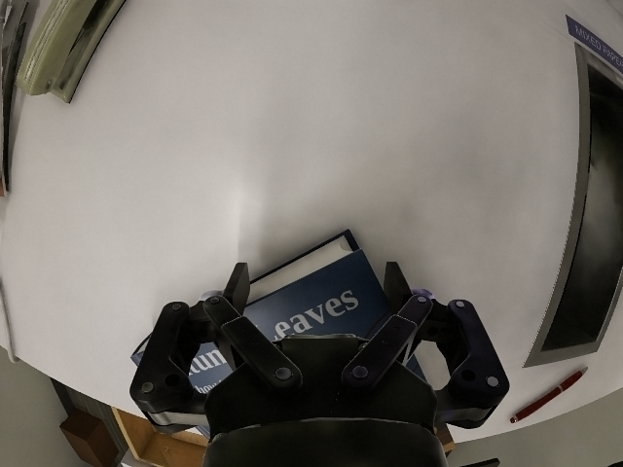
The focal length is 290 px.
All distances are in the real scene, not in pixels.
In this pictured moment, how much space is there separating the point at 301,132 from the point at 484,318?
21.5 centimetres

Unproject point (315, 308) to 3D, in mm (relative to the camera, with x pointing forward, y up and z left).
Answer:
(163, -44, -3)

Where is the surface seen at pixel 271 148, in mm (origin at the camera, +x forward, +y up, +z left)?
(187, 57, 27)

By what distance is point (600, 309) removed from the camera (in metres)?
0.23

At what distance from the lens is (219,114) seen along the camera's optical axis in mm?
182

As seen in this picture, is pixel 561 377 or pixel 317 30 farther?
pixel 561 377

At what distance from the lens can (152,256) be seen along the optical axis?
0.673 ft

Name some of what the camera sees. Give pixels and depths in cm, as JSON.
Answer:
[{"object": "red pen", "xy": [566, 385], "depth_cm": 22.7}]

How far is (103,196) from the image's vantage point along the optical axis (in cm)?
19.5

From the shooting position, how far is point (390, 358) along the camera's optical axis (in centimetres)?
9.4

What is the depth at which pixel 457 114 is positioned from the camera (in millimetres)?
179

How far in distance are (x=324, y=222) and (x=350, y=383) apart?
0.13 metres

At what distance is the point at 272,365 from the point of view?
0.300ft

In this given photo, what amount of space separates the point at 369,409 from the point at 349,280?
8.4cm

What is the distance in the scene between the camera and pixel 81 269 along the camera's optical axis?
210 mm

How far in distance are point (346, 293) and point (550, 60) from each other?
27.3 cm

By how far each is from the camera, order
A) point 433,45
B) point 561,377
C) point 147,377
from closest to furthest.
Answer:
point 147,377, point 433,45, point 561,377

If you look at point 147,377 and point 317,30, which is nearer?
point 147,377
